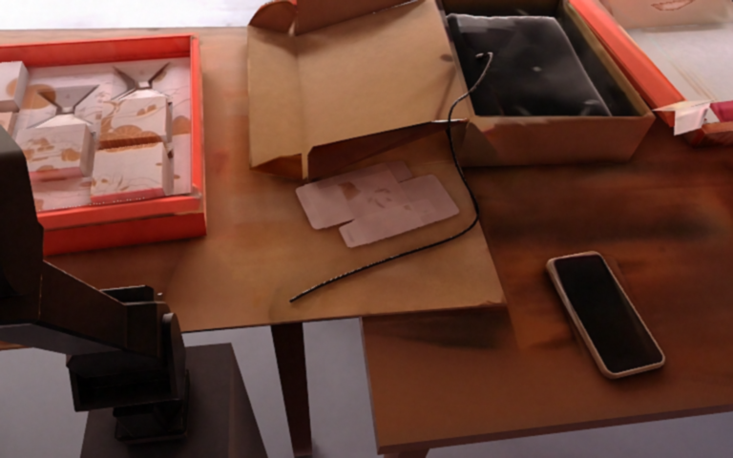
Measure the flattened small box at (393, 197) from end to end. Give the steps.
Real span: about 19.4 cm
Edge pixels: (310, 221), (440, 184)
Apparent span = sqrt((440 - 310)^2 + (221 - 184)^2) = 135 px
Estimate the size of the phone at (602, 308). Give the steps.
Real span: about 16.1 cm
Edge pixels: (572, 254), (638, 373)
Apparent span = sqrt((638 - 572)^2 + (373 - 254)^2) = 136 px
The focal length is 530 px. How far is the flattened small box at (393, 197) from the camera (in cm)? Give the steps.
Depth = focal length * real span / apparent span = 530 * 19.4 / 135 = 76.2 cm
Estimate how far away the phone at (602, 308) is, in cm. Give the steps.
Depth = focal length * real span / apparent span = 530 * 16.1 / 136 = 62.7 cm
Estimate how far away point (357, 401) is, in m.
1.289
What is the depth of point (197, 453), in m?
0.521
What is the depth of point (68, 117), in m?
0.748
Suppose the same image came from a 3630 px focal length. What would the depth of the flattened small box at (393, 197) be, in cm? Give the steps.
Depth = focal length * real span / apparent span = 3630 * 19.4 / 135 = 521.6 cm
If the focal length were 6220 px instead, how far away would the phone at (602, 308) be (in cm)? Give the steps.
Depth = focal length * real span / apparent span = 6220 * 16.1 / 136 = 736.3 cm
